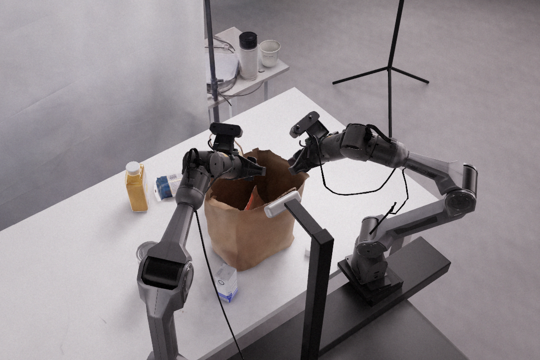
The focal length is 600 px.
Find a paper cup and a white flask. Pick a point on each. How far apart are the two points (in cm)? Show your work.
Paper cup: pixel (270, 53), depth ≈ 242.3 cm
White flask: pixel (248, 51), depth ≈ 234.4 cm
Offset across the image ≈ 9.6 cm
Depth offset = 242.3 − 234.4 = 7.9 cm
Distance = √(offset across the image² + depth offset²) = √(9.6² + 7.9²) = 12.4 cm
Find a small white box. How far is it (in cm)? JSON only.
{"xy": [227, 293], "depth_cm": 155.2}
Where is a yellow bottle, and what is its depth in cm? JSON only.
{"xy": [137, 190], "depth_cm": 173.6}
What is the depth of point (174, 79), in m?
2.190
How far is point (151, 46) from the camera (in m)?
2.077
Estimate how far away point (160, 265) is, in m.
1.137
